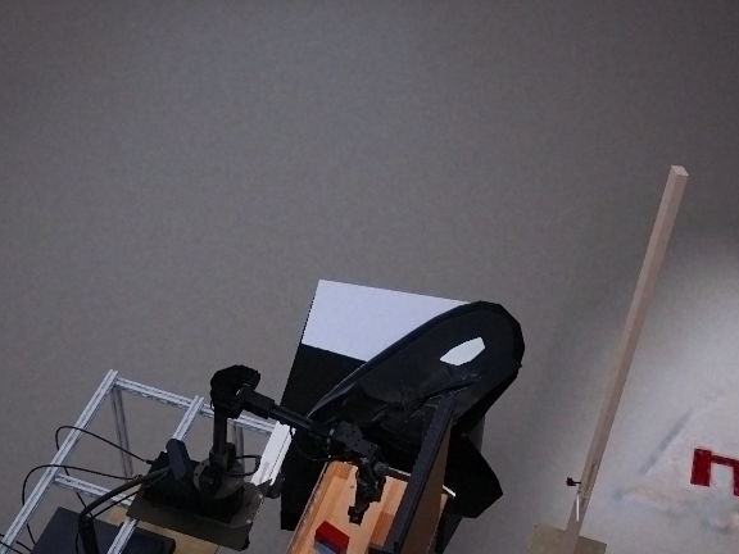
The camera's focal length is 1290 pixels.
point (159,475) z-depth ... 228 centimetres
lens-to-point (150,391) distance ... 287 centimetres
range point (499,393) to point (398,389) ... 24 centimetres
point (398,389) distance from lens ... 288 centimetres
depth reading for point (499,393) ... 294 centimetres
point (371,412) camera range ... 285 centimetres
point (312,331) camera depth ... 306 centimetres
